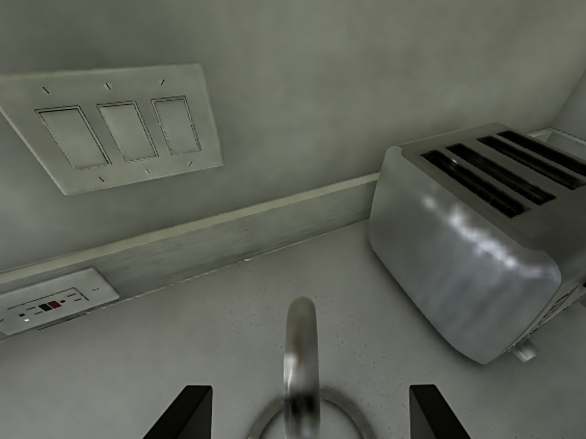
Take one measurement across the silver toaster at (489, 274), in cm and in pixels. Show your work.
Actual size ≈ 32.5 cm
Edges: (456, 349), (547, 143)
Size in the image = sqrt((547 - 456)^2 + (349 - 143)^2) = 225 px
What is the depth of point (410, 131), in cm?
47.1
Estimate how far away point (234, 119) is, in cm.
32.5
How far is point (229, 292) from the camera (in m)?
0.41
